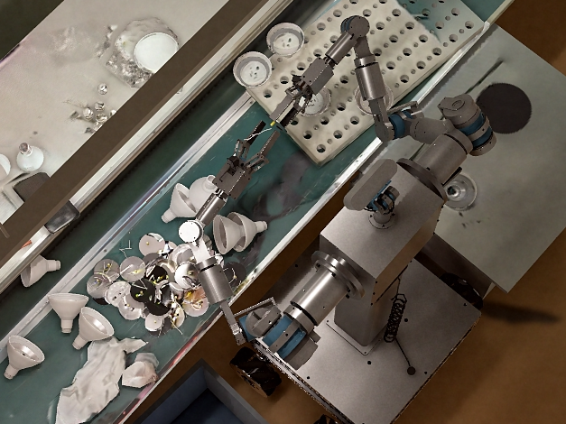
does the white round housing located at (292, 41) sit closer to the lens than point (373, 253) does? No
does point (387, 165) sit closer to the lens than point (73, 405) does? Yes
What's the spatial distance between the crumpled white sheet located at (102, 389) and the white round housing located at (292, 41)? ~1.21 meters
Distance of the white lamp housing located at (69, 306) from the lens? ~3.59 meters
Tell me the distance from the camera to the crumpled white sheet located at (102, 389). ~3.58 meters
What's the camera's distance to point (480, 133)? ~3.24 meters
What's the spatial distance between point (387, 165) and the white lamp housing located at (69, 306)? ~1.13 meters
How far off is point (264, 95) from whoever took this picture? ~3.90 meters
